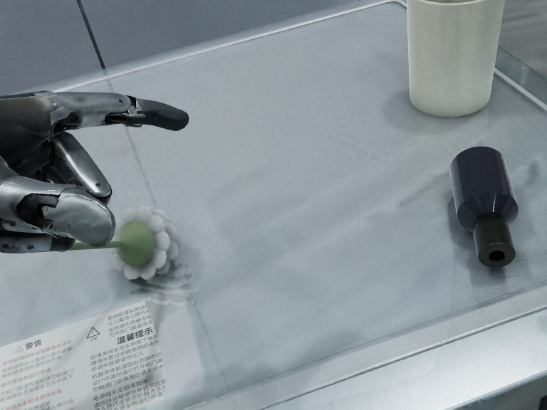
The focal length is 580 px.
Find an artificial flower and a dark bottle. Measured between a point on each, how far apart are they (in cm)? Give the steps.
Artificial flower: pixel (137, 230), depth ≈ 41.7 cm
Dark bottle: pixel (478, 178), depth ≈ 41.3 cm
Difference in the image plane ≈ 24.9 cm
Depth difference = 41.7 − 41.3 = 0.4 cm
Total distance = √(difference in the image plane² + depth difference²) = √(24.9² + 0.4²) = 24.9 cm
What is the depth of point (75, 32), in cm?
98.0
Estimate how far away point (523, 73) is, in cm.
57.9
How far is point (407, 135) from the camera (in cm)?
53.3
